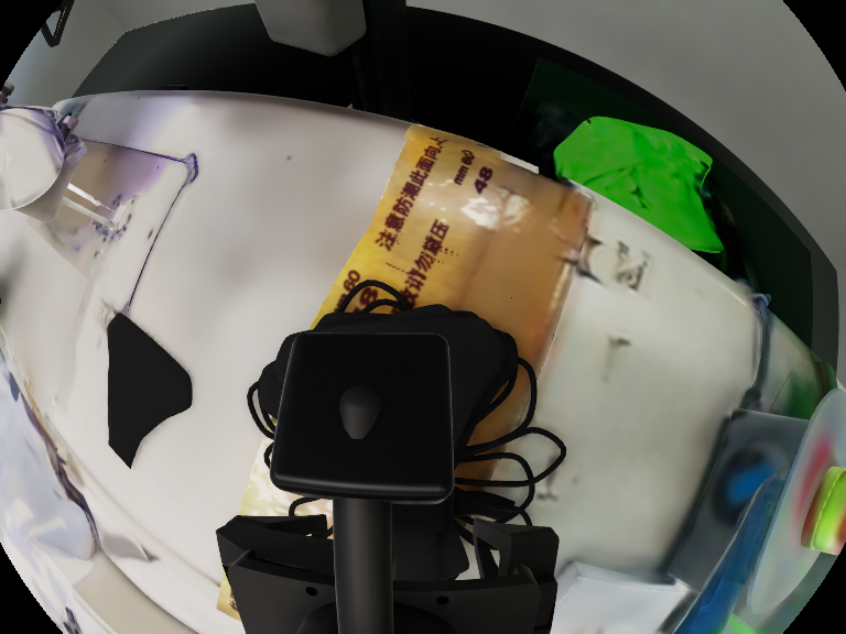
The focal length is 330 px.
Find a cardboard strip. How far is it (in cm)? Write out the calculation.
Position in the image: (513, 261)
Edge pixels: (369, 227), (567, 293)
Apparent size = sqrt((567 - 369)^2 + (293 - 227)^2) = 209 px
Physical size ≈ 17.7 cm
Depth = focal length * physical size / apparent size = 330 * 17.7 / 209 = 27.9 cm
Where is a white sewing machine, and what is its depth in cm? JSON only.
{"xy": [123, 221], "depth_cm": 27.7}
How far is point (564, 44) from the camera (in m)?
1.176
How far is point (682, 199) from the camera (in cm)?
50.5
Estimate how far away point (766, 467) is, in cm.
16.6
